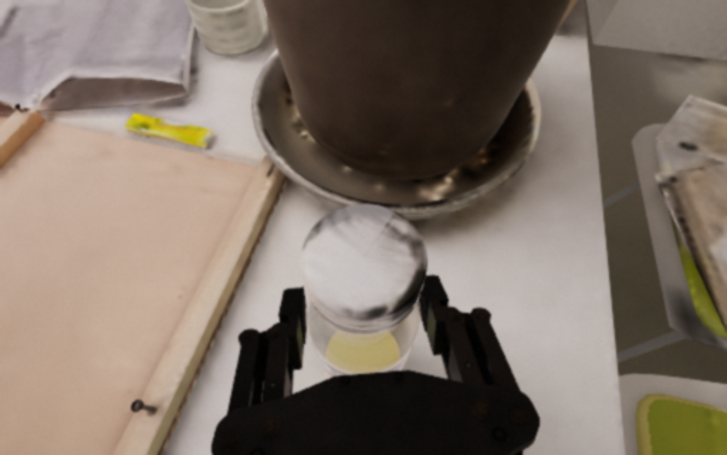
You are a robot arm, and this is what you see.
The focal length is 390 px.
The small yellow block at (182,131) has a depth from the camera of 39.5 centimeters.
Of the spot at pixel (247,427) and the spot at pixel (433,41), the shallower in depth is the spot at pixel (247,427).
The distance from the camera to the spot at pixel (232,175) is 37.5 centimeters.
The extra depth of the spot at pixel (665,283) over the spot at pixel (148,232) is 30.3 centimeters.
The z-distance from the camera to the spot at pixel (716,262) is 61.5 centimeters.
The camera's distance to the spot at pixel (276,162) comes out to 33.6 centimeters.
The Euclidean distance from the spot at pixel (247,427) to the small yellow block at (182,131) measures 35.9 centimeters.
